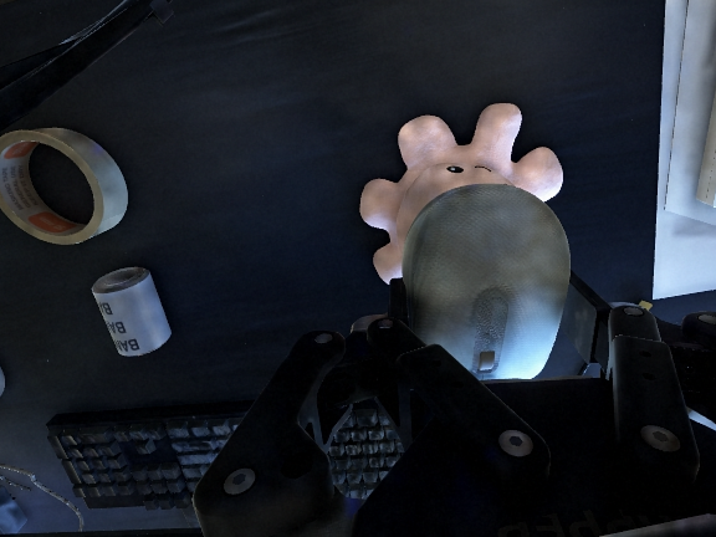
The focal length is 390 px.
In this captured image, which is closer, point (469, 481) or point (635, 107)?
point (469, 481)

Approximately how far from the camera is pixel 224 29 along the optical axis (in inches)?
12.08

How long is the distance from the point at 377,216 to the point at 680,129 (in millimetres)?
254

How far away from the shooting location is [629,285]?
348 mm

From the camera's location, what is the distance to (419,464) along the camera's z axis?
0.239 feet

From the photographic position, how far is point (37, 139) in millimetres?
331

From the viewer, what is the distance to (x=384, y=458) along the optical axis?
17.33 inches

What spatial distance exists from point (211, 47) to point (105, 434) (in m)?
0.425

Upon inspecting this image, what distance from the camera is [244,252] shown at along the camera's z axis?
38.4 cm

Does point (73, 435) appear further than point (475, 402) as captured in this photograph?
Yes

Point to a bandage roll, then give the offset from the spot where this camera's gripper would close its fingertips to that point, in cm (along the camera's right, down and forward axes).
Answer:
[128,311], offset (-25.8, 3.0, 21.3)

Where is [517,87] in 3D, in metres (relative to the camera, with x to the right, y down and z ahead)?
(0.127, -0.143, 0.294)

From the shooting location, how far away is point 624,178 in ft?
1.017

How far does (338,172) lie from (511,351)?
0.241 meters

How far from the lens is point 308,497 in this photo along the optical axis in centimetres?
6.9

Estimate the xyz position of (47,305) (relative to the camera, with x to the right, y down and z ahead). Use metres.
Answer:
(-0.317, 0.038, 0.438)

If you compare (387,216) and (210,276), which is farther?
(210,276)

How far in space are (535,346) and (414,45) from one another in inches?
9.89
